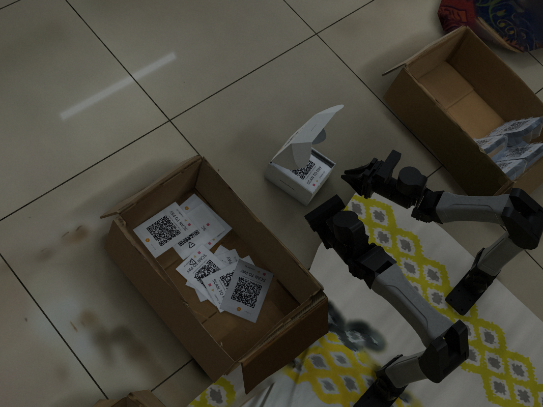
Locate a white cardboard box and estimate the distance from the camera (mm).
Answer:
(299, 153), 1890 mm

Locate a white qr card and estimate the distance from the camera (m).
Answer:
[248,278], 1.951 m

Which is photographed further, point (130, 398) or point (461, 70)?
point (461, 70)

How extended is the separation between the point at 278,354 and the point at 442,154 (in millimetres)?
829

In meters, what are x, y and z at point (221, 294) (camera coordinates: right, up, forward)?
(-0.133, -0.241, 1.918)

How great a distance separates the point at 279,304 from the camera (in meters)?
1.943

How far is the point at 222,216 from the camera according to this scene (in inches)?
79.57

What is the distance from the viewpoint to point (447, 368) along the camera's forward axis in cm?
151.6

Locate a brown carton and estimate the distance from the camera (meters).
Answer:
(446, 113), 2.110 meters

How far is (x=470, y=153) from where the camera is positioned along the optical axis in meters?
2.105

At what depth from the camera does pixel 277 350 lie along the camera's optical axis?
1.772 meters

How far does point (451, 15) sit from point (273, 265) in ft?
3.693

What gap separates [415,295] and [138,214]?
2.506 feet

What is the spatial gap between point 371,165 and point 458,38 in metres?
0.675

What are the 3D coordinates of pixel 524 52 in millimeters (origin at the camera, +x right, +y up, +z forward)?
(866, 518, 2465)

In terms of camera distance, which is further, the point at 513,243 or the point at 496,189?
the point at 496,189

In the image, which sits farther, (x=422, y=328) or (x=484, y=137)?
(x=484, y=137)

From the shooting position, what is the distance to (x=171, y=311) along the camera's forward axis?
1786 mm

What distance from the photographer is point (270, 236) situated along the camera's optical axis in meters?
1.858

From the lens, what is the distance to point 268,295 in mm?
1949
